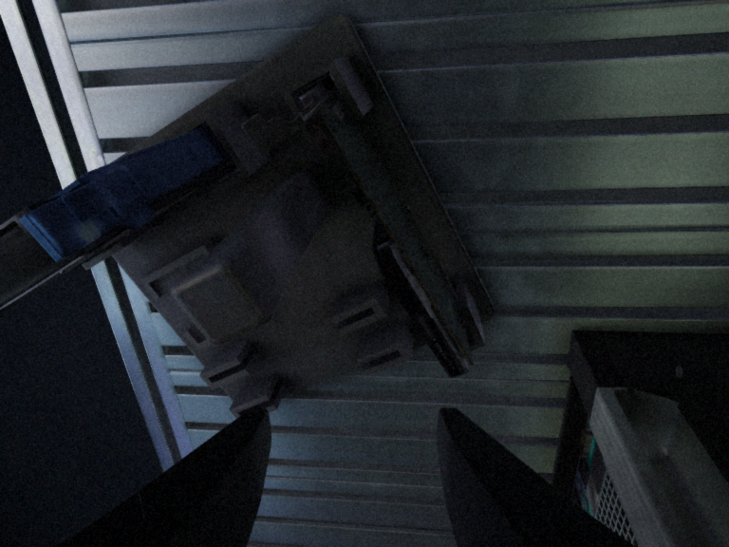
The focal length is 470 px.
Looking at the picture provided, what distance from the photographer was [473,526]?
0.266 ft

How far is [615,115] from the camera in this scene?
260 millimetres

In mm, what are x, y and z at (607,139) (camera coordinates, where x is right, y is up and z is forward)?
(137, 76, 266)

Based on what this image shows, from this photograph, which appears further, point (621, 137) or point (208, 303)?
point (621, 137)

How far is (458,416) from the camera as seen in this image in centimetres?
10.1

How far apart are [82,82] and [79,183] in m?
0.173

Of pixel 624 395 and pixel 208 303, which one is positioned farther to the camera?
pixel 624 395

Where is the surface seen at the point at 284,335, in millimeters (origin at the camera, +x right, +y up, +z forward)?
(-59, -46, 346)

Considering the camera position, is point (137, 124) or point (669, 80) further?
point (137, 124)

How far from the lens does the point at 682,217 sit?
0.281m

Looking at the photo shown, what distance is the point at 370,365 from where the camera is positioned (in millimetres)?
321

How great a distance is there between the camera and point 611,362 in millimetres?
288

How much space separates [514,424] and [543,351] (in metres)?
0.072

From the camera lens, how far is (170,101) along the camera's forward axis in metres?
0.286

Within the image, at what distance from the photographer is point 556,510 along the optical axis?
2.64 inches

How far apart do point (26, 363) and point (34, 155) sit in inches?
29.42

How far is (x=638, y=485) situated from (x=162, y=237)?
0.308 m

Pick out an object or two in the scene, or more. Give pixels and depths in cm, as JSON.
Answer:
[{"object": "hard drive", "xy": [113, 199], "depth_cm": 16.5}, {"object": "graphics card", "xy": [438, 322], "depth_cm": 23.5}]
